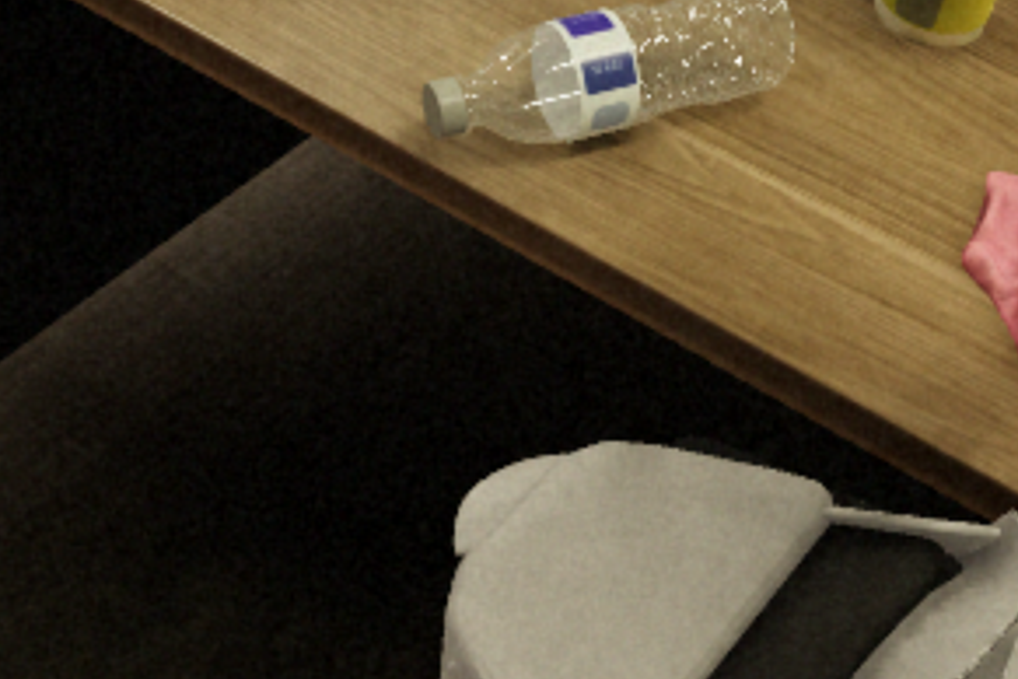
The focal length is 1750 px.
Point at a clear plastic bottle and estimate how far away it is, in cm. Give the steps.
Position in the image: (736, 36)
Edges: (465, 104), (793, 22)
Size in the image = √((793 − 465)² + (104 − 22)²) = 338 px
True size ≈ 19.0 cm
Depth = focal length × true size ÷ size in the image = 1750 × 19.0 ÷ 338 = 98.4 cm
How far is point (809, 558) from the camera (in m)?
0.66
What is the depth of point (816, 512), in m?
0.66
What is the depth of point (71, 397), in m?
1.70
